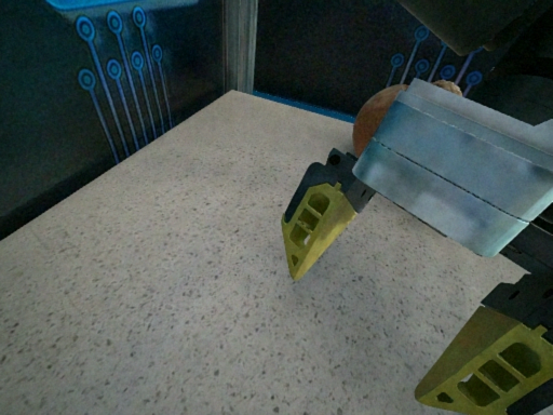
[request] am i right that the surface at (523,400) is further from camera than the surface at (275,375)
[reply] no
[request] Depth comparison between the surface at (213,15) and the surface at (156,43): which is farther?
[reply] the surface at (213,15)
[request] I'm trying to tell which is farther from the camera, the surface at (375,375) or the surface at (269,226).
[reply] the surface at (269,226)
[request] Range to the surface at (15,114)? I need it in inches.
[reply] 9.0 inches
